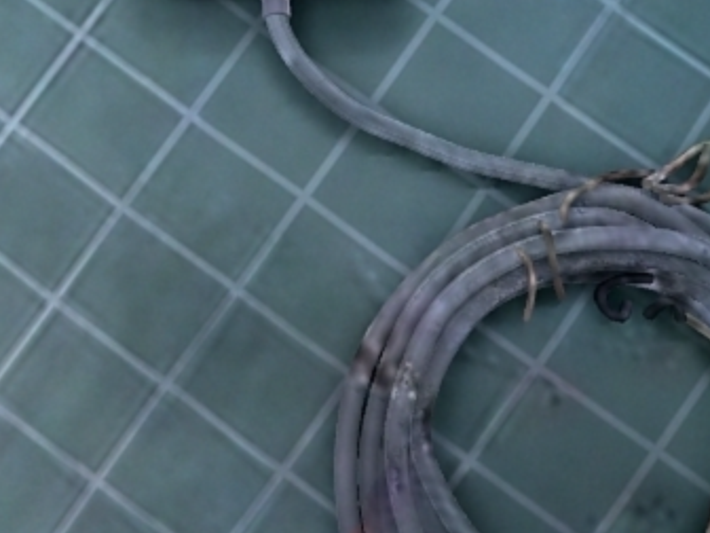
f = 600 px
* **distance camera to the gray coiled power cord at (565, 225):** 20.3 cm
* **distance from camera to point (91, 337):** 19.6 cm
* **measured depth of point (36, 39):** 19.0 cm
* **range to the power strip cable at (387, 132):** 20.1 cm
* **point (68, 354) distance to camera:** 19.5 cm
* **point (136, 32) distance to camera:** 19.5 cm
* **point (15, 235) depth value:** 19.1 cm
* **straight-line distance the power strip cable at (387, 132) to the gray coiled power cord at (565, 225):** 6.3 cm
